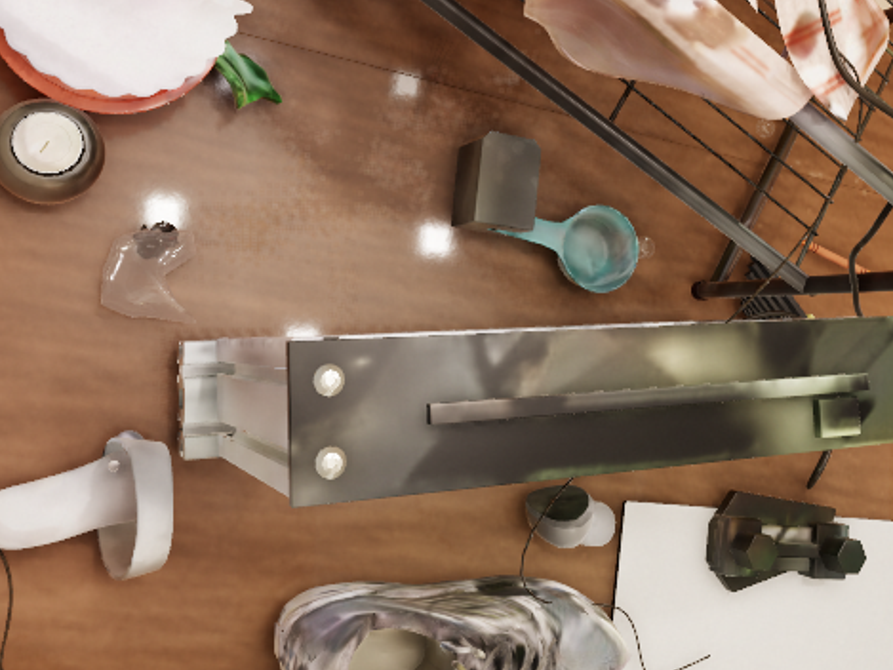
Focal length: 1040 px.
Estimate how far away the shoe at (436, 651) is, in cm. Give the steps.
Physical size: about 25.5 cm
Opposite edges: (278, 658), (626, 643)
Size in pixels = sqrt((626 - 278)^2 + (658 - 643)^2) = 348 px
Depth = focal length * physical size / size in pixels = 1040 * 25.5 / 348 = 76.2 cm
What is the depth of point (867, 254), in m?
0.998
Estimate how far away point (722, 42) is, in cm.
54.5
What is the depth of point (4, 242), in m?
0.689
